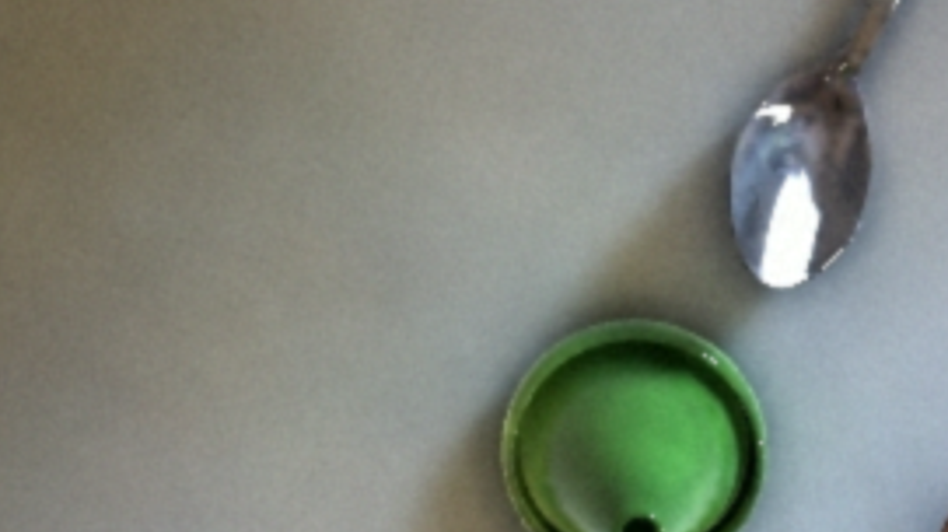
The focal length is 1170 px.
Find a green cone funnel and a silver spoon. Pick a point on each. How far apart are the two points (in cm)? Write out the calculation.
Green cone funnel: pixel (599, 404), depth ≈ 28.4 cm
Silver spoon: pixel (813, 180), depth ≈ 29.3 cm
Difference across the image ≈ 7.7 cm
Depth difference = 29.3 - 28.4 = 0.9 cm
Straight-line distance = √(difference across the image² + depth difference²) = √(7.7² + 0.9²) = 7.8 cm
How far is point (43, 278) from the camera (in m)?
0.311
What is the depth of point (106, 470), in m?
0.323
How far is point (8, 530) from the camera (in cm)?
32.8
